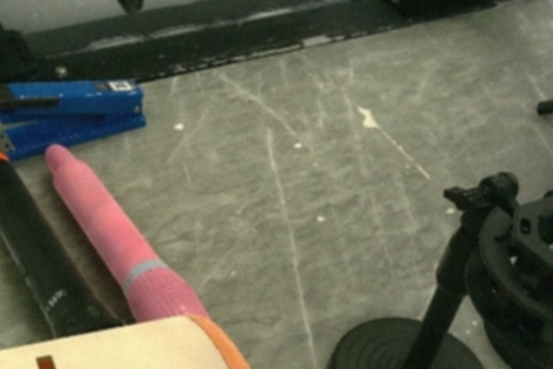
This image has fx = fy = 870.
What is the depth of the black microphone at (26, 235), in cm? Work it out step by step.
Physical span ≈ 3.5 cm
Endpoints: (7, 246), (50, 223)
Span in the image = √((50 - 7)² + (246 - 223)²) = 49 px
Depth = focal length × physical span / span in the image = 870 × 3.5 / 49 = 62.1 cm
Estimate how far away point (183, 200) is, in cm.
71.6
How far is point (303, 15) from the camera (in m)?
0.93
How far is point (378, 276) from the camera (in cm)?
66.9
